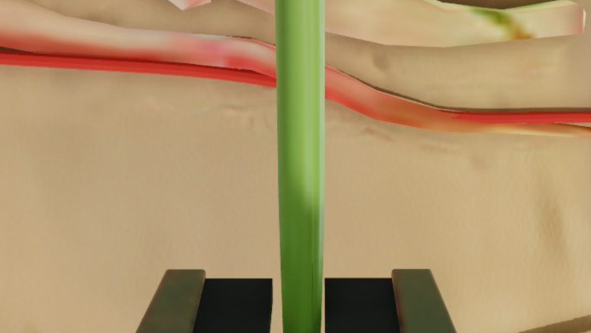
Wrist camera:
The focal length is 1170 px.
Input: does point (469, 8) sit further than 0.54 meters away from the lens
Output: No
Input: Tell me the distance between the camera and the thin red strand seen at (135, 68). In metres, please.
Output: 0.289 meters
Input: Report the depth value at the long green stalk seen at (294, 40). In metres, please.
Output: 0.112 meters
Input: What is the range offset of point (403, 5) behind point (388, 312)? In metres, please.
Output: 0.174 meters
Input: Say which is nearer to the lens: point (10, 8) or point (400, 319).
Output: Point (400, 319)
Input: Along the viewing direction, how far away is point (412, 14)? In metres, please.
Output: 0.297 meters
